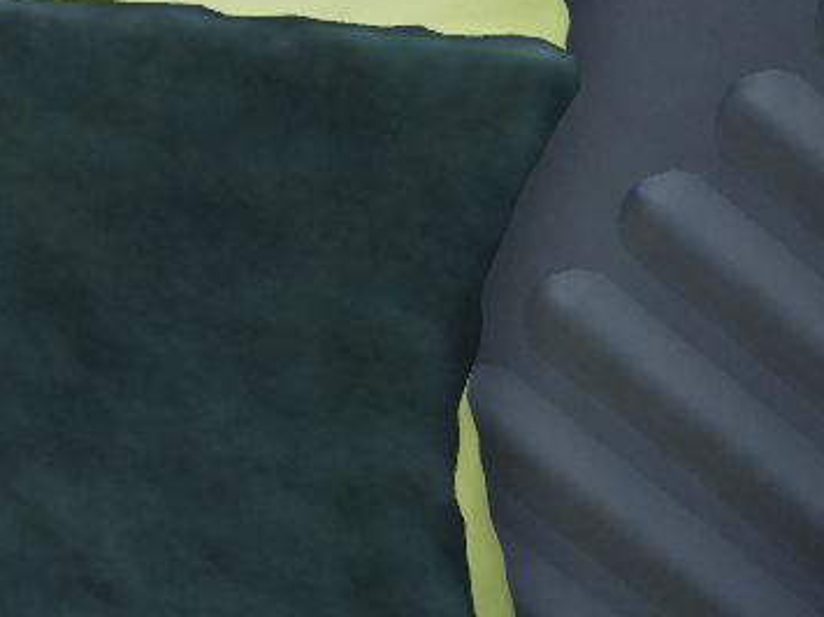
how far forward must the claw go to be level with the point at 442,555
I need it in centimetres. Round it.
2 cm from the fingertips.
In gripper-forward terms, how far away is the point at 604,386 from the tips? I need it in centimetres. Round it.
The point at 604,386 is 5 cm ahead.
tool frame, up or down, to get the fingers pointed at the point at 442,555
Move the gripper down.
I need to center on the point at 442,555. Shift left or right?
Right for the point at 442,555.
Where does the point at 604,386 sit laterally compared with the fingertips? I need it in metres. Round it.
Close to 0.04 m to the right.
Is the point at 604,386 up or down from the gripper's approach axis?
It's down.
